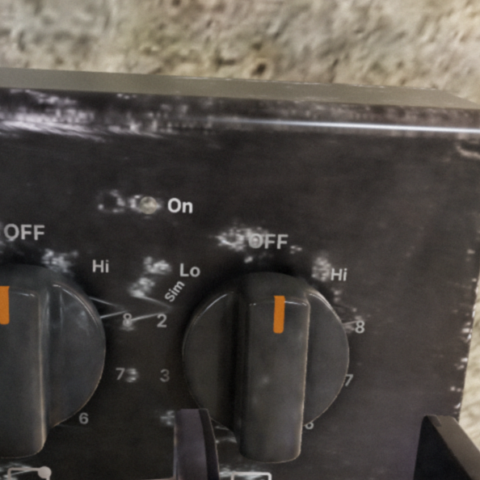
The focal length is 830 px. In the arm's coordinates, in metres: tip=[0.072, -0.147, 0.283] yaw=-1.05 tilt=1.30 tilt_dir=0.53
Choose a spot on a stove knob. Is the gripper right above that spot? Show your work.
Stove knob: pixel (2, 364)
Spot straight below the gripper: below the picture
Gap right in the picture ≈ -0.074 m
Gap up in the picture ≈ 0.053 m
Picture right, in the arm's axes = (cos(yaw), sin(yaw)) = (cos(-1.05), sin(-1.05)) = (0.498, -0.867)
Picture up, in the arm's axes = (-sin(yaw), cos(yaw)) = (0.867, 0.498)
Move = gap right × picture right + gap up × picture up = -0.074 × (0.498, -0.867) + 0.053 × (0.867, 0.498) = (0.009, 0.091) m
New position = tip + move = (0.072, -0.147) + (0.009, 0.091) = (0.081, -0.056) m
Distance to move = √(0.009² + 0.091²) = 0.091 m
Lined up (within 0.02 m)? 0.091 ≥ 0.02, so no
